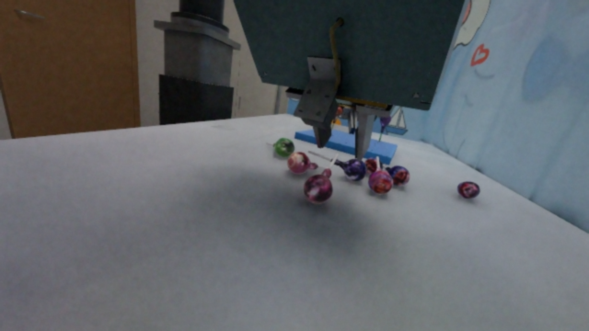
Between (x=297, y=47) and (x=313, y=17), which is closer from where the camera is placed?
(x=313, y=17)

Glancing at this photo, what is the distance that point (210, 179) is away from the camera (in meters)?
0.209

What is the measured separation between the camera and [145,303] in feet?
0.294

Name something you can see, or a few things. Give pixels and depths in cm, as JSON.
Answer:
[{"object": "pink lollipop", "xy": [318, 191], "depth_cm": 18.6}, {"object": "purple lollipop", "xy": [353, 170], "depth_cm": 26.6}, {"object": "green lollipop", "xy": [284, 150], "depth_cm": 30.9}]

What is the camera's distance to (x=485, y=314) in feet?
0.379

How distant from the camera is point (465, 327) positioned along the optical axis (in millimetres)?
106

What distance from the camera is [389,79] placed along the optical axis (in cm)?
14.3

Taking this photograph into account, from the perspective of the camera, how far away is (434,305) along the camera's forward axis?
115 millimetres

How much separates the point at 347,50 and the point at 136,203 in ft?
0.589

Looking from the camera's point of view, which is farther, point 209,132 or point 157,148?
point 209,132

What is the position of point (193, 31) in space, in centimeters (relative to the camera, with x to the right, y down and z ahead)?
(-22.0, -29.2, 47.4)

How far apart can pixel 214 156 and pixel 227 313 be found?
8.18 inches

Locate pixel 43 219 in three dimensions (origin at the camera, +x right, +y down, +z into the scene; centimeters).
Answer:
(-14.2, 3.1, 12.3)

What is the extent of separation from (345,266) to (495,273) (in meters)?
0.112

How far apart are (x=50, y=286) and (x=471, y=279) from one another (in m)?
0.222

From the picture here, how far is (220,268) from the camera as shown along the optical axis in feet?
0.370

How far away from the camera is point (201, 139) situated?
0.335 m
